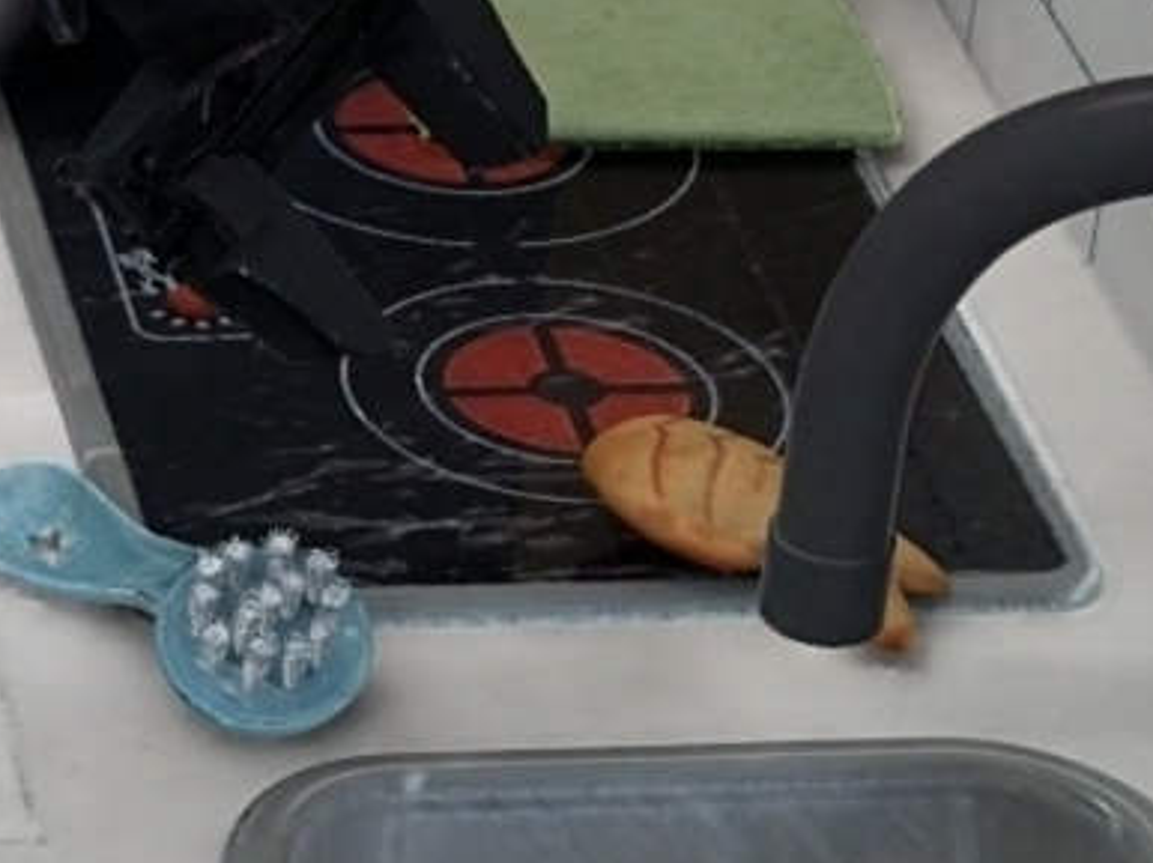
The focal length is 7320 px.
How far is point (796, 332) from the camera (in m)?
1.522
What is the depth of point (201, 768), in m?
1.362
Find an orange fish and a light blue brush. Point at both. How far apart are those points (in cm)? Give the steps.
Orange fish: pixel (688, 488), depth ≈ 142.2 cm
Light blue brush: pixel (264, 643), depth ≈ 135.9 cm
Gap in the image plane ≈ 8.8 cm
Depth gap = 142.2 − 135.9 = 6.3 cm
Straight-line distance = √(gap in the image plane² + depth gap²) = √(8.8² + 6.3²) = 10.8 cm
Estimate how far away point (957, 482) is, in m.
1.471
